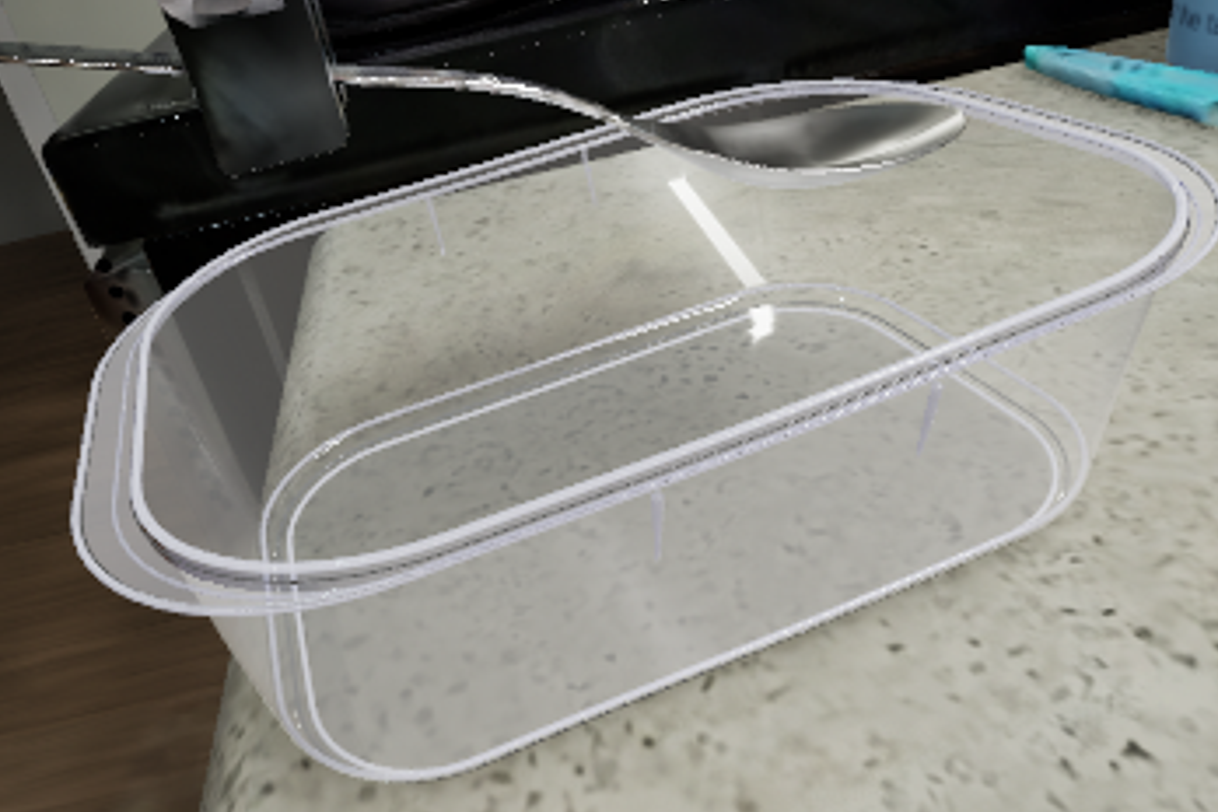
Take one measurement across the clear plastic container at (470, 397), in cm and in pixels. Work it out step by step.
Actual span ≈ 18.0 cm
Edge pixels: (133, 600), (1189, 159)
Span in the image = sqrt((1189 - 133)^2 + (600 - 159)^2) = 1144 px
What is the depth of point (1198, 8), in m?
0.33
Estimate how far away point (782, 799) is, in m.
0.14
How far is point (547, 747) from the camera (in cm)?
15.6
